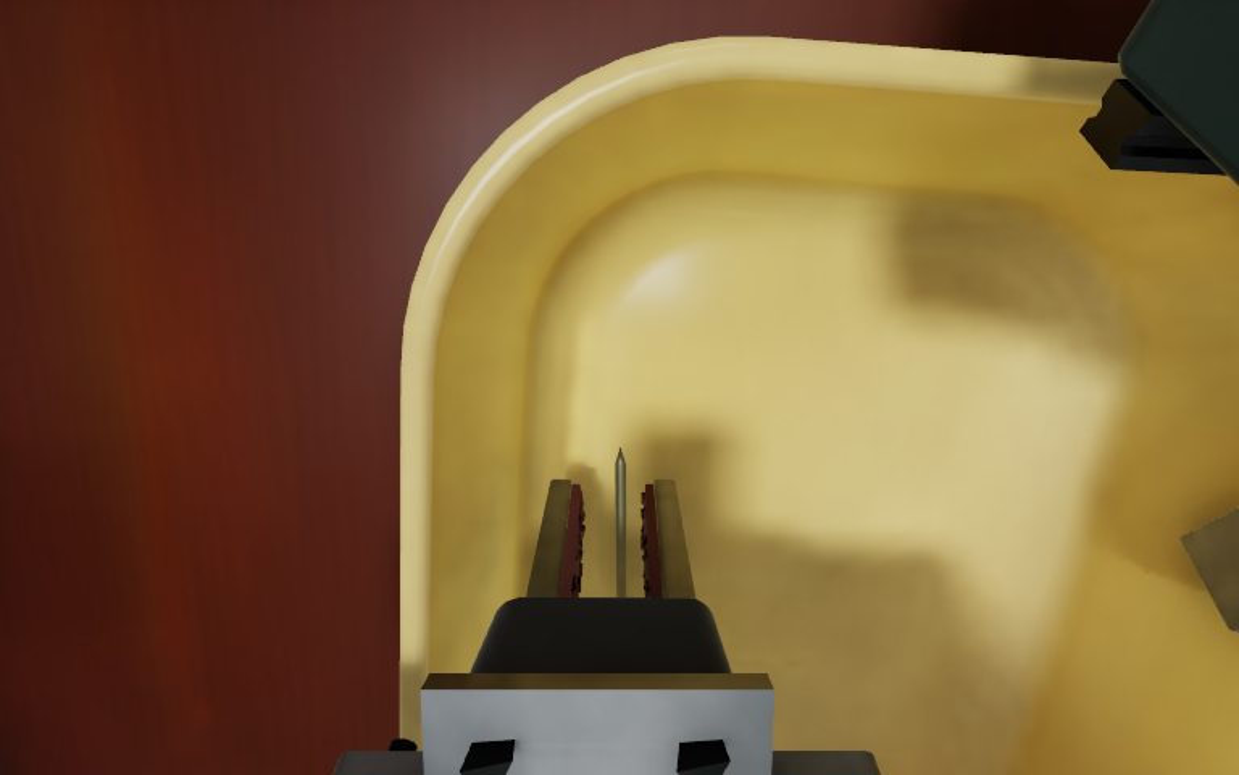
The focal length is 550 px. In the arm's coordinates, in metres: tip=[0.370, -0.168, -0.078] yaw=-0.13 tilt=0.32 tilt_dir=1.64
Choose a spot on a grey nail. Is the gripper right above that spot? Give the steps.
Grey nail: pixel (620, 530)
Going straight down, the gripper lands at: (616, 490)
Gap right in the image: about 0.000 m
Gap up in the image: about -0.011 m
Image right, in the arm's axes = (cos(yaw), sin(yaw)) = (cos(-0.13), sin(-0.13)) = (0.992, -0.130)
Image up, in the arm's axes = (-sin(yaw), cos(yaw)) = (0.130, 0.992)
Move = gap right * image right + gap up * image up = 0.000 * (0.992, -0.130) + (-0.011) * (0.130, 0.992) = (-0.001, -0.011) m
Goal = tip + move = (0.370, -0.168) + (-0.001, -0.011) = (0.369, -0.179) m
Length of the move = sqrt((-0.001)^2 + (-0.011)^2) = 0.011 m
Lined up (within 0.02 m)? 0.011 < 0.02, so yes
